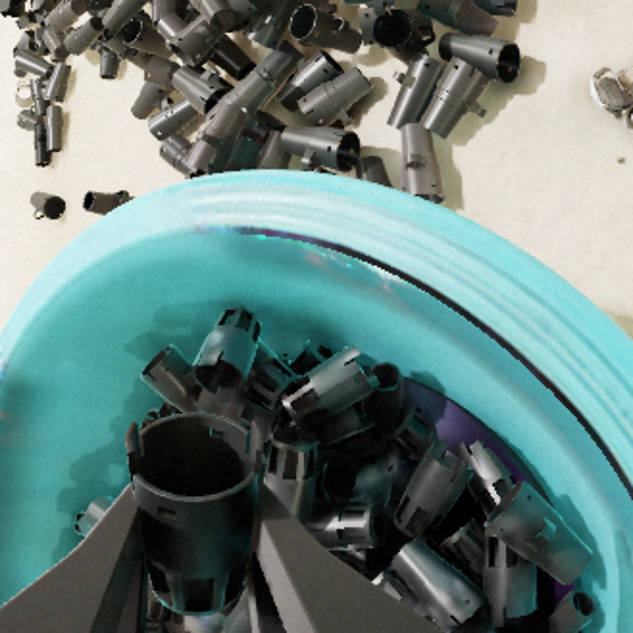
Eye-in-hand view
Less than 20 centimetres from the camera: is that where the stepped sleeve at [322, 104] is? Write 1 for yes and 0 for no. 0
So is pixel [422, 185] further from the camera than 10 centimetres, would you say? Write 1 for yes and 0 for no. 1
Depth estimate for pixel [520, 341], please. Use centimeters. 13.5 centimetres.
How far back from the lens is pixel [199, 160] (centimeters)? 31.3 centimetres.
